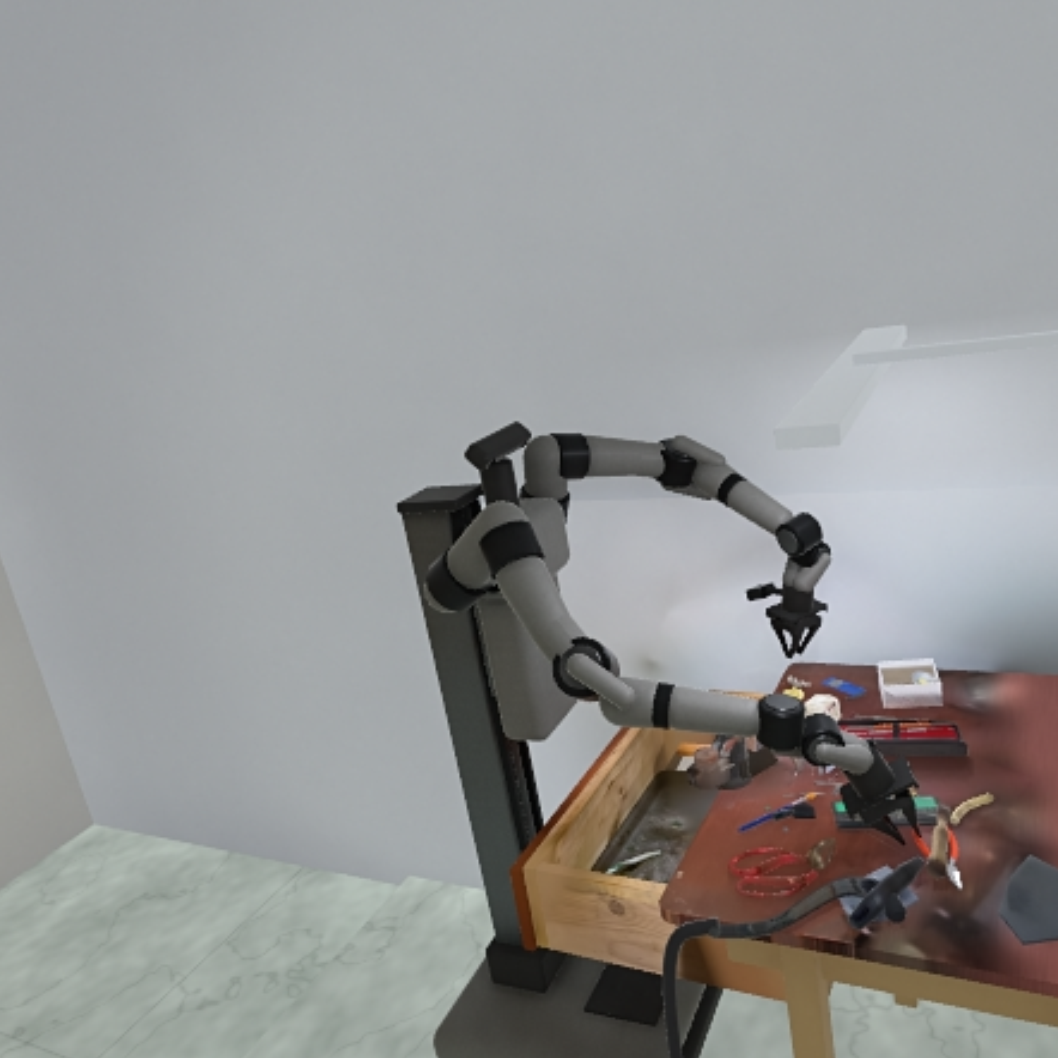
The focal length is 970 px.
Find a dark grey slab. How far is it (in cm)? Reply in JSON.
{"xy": [1037, 908], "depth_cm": 118.5}
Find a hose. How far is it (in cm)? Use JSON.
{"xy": [755, 929], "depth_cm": 122.3}
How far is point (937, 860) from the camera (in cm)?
125.6
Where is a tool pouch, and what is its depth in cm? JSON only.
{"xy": [934, 743], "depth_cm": 147.3}
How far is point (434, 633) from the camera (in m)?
1.790
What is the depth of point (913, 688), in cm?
168.7
